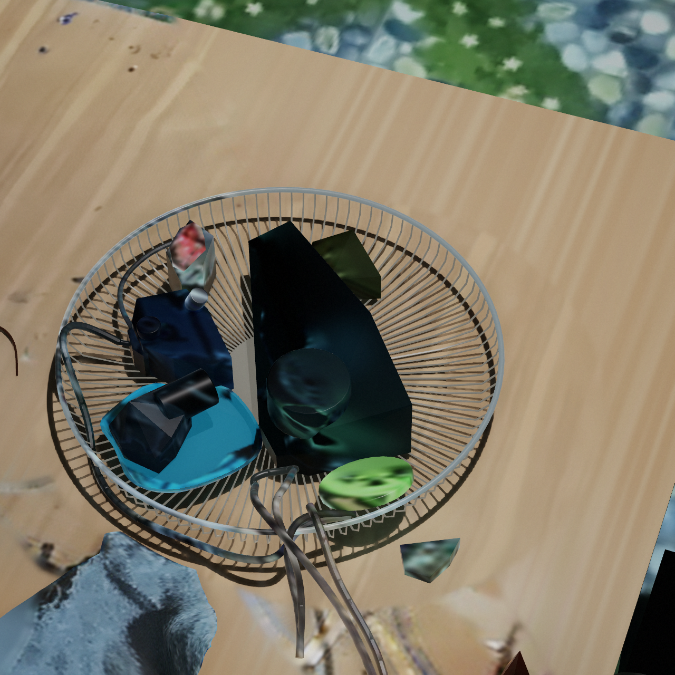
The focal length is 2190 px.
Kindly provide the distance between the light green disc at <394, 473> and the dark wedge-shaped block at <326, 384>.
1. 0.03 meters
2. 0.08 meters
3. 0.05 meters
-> 2
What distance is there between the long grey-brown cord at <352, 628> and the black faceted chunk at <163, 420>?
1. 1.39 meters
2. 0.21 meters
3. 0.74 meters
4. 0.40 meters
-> 2
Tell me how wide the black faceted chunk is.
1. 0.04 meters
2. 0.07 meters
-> 1
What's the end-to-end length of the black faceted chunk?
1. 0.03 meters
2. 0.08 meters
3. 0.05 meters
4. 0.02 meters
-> 2
